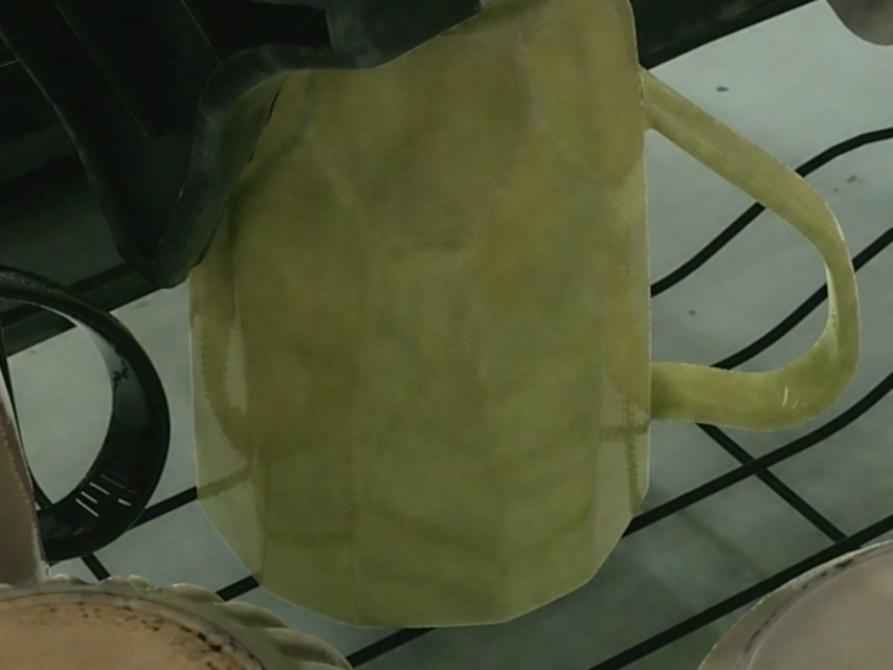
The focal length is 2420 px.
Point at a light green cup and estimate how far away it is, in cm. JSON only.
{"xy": [407, 305], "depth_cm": 37.9}
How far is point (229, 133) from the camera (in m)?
0.338
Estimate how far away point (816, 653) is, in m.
0.276
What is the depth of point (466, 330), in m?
0.382
